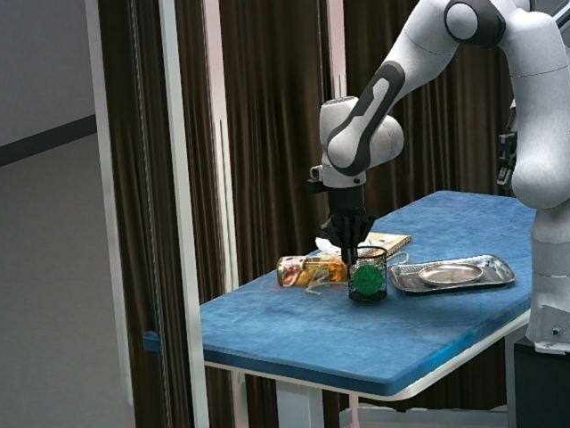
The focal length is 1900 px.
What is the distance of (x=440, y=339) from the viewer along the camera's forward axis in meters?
3.724

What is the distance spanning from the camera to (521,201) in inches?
138.25

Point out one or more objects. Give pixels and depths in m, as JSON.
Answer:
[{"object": "round dish", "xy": [463, 275], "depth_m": 4.087}, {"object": "rectangular metal tray", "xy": [399, 275], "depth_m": 4.123}, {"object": "black mesh pen cup", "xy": [384, 293], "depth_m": 3.961}, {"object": "drink bottle", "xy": [330, 269], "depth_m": 4.068}]

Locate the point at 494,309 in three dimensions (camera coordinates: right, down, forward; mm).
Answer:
(428, 195, 3872)

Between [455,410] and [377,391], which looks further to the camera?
[455,410]

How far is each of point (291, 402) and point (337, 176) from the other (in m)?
0.465

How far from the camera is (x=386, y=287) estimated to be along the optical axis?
3.967 metres

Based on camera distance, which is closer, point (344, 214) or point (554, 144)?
point (554, 144)

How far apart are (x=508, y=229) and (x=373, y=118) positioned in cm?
84.1

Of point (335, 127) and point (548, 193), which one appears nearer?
point (548, 193)

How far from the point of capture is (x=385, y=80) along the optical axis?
143.90 inches

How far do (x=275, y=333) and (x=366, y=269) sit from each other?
0.264 metres

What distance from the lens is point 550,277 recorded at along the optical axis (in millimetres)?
3589

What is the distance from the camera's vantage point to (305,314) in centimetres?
392.2

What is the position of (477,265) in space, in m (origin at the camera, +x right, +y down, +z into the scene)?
(0.422, 0.112, 4.152)

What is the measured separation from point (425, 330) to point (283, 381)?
0.984 ft

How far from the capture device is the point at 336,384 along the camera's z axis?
359.9 centimetres

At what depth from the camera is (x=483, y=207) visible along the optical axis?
4607 millimetres
